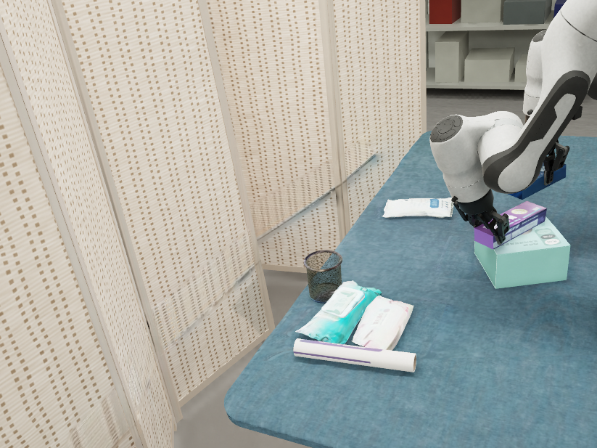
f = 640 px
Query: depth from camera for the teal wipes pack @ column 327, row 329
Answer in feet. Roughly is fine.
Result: Roughly 4 feet from the viewpoint.
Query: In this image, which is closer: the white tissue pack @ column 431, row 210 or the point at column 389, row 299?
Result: The point at column 389, row 299 is closer.
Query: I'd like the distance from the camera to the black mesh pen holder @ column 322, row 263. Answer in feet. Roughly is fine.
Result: 5 feet or so.
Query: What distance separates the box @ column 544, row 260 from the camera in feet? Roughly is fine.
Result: It's about 5 feet away.
